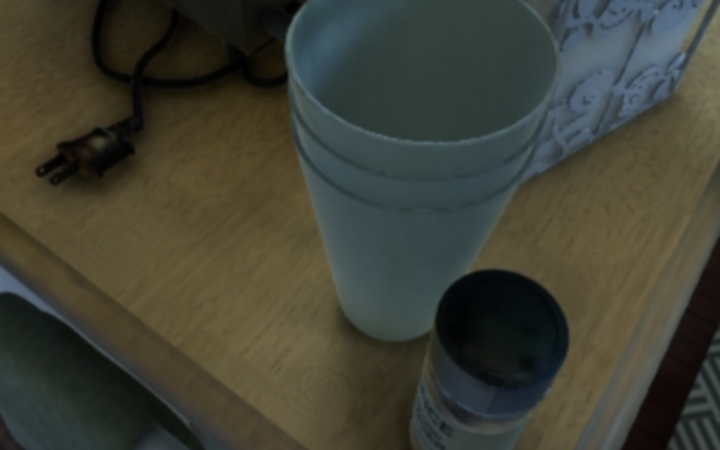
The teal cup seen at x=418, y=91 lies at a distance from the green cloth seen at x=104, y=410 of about 25.7 centimetres.
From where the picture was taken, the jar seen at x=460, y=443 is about 25.4 centimetres away.
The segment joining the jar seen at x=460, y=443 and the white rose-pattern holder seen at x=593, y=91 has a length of 21.1 centimetres.
